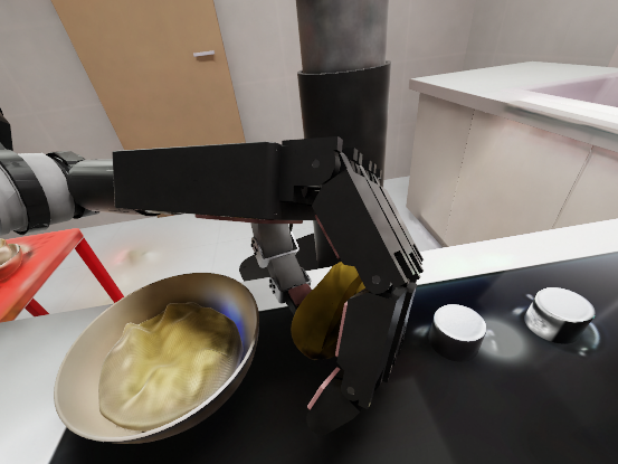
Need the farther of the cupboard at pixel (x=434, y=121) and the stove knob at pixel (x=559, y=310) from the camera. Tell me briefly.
The cupboard, it's more distant.

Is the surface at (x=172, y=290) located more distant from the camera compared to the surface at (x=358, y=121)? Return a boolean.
false

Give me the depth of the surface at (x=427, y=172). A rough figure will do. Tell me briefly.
It's 63 inches away.

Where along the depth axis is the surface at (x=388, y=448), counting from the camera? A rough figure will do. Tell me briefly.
The depth is 7 inches.

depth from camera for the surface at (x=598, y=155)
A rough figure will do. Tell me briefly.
It's roughly 29 inches from the lens.

